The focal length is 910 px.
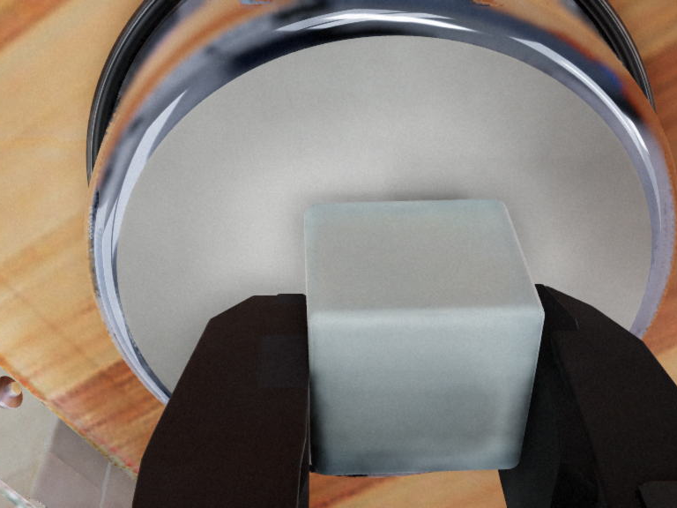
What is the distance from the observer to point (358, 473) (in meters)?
0.106

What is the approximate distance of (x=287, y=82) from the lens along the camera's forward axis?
0.117 metres

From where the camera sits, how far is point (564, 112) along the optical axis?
12.0 centimetres

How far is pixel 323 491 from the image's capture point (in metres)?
0.206

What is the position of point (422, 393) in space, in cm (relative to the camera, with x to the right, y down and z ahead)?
(0.9, 1.5, 10.0)

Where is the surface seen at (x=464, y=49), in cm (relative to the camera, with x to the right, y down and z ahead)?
(1.6, -2.6, 11.5)

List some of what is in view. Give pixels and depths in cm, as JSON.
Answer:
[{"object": "light grey cube", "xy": [457, 303], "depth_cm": 9.5}]

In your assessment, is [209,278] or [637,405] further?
[209,278]

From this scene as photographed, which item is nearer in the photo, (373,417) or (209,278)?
(373,417)

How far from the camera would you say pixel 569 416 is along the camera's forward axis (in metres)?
0.091

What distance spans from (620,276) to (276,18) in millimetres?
63

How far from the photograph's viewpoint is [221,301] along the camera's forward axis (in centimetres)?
13.6

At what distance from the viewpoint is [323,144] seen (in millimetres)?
121

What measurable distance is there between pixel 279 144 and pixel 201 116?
0.011 metres

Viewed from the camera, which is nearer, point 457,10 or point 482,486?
point 457,10

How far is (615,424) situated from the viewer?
0.090 m

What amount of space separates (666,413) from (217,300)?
2.66 inches
